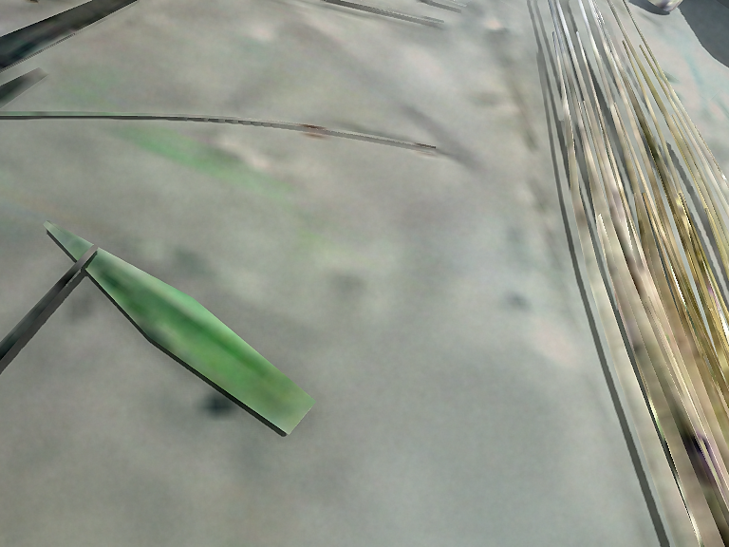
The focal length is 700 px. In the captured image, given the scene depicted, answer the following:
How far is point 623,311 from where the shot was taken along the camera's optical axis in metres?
0.222

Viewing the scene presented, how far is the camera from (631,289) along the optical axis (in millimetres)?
223

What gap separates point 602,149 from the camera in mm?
271

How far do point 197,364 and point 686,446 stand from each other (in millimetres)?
130

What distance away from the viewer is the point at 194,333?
6.38 inches

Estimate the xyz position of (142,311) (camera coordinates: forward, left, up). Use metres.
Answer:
(0.163, 0.051, -0.009)

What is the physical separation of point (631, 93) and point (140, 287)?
0.730 ft

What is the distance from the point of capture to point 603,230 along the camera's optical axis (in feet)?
0.800

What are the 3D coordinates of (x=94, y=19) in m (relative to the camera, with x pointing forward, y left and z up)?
(0.234, 0.089, 0.084)

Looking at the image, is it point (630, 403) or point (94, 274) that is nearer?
point (94, 274)

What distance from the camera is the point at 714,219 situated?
0.256 meters

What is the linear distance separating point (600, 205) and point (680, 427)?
89 mm

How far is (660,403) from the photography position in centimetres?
19.7

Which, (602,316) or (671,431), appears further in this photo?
(602,316)

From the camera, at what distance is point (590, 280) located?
0.760 ft

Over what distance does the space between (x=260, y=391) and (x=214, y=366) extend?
0.012 m

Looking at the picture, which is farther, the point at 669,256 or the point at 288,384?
the point at 669,256
